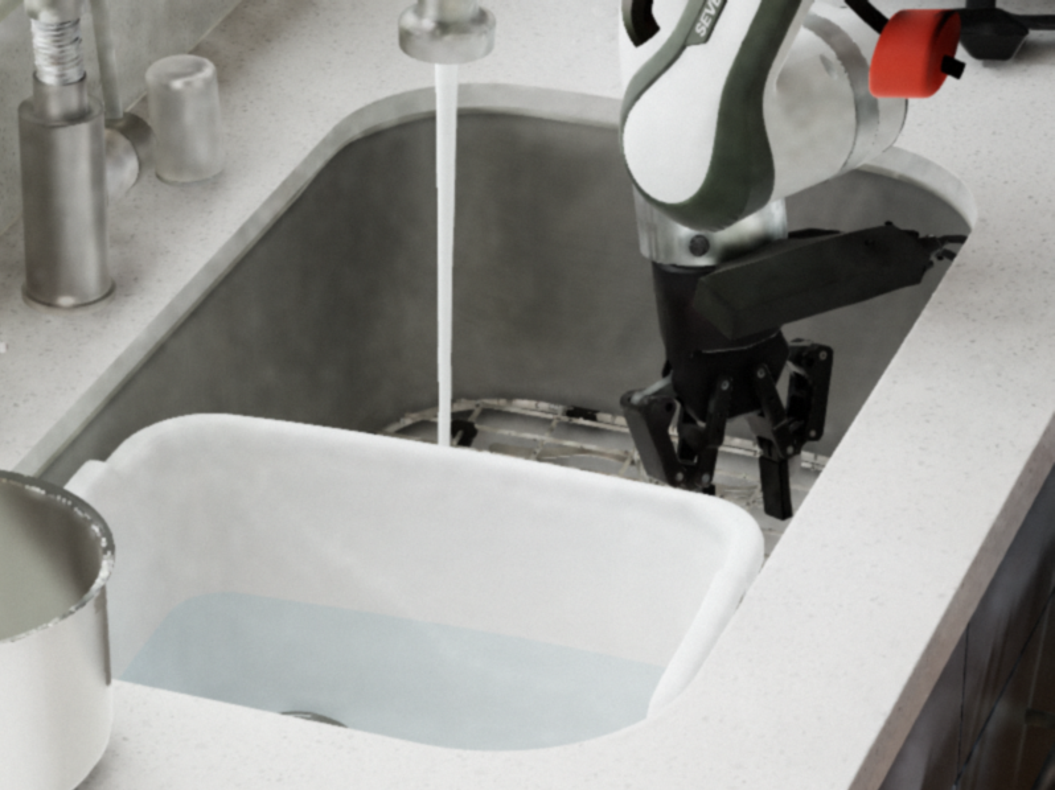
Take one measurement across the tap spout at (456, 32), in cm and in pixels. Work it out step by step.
Actual size ≈ 5.3 cm
Edges: (398, 32), (495, 32)
Size in the image = 495 − 398 = 97 px
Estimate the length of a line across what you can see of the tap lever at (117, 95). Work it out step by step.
Actual size ≈ 9.2 cm
Edges: (92, 22), (145, 175)
Size in the image = √((145 − 92)² + (175 − 22)²) = 162 px
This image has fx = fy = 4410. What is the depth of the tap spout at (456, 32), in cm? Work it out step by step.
Distance from the camera = focal length × actual size ÷ size in the image = 4410 × 5.3 ÷ 97 = 241.0 cm
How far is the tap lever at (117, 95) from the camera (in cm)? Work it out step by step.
Distance from the camera = focal length × actual size ÷ size in the image = 4410 × 9.2 ÷ 162 = 250.4 cm
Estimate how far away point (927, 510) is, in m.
2.30
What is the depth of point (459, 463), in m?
2.42
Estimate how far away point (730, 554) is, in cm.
233.5
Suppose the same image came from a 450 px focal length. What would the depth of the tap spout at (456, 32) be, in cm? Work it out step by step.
Distance from the camera = focal length × actual size ÷ size in the image = 450 × 5.3 ÷ 97 = 24.6 cm
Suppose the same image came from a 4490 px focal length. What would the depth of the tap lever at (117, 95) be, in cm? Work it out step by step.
Distance from the camera = focal length × actual size ÷ size in the image = 4490 × 9.2 ÷ 162 = 255.0 cm
